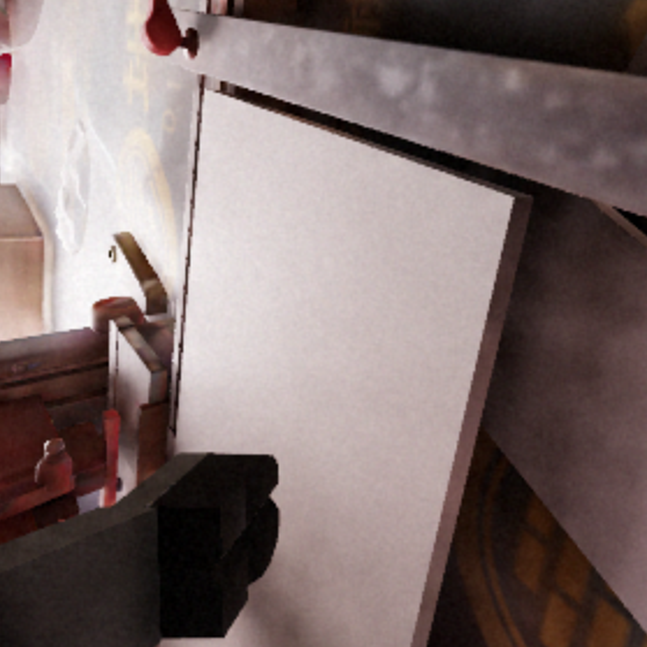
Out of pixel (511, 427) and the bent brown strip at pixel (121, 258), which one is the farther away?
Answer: the bent brown strip at pixel (121, 258)
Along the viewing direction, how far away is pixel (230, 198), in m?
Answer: 0.286 m
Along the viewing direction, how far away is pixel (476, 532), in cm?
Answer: 24.9 cm
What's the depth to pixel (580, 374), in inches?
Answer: 6.3 in
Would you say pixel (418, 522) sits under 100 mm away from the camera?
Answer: no
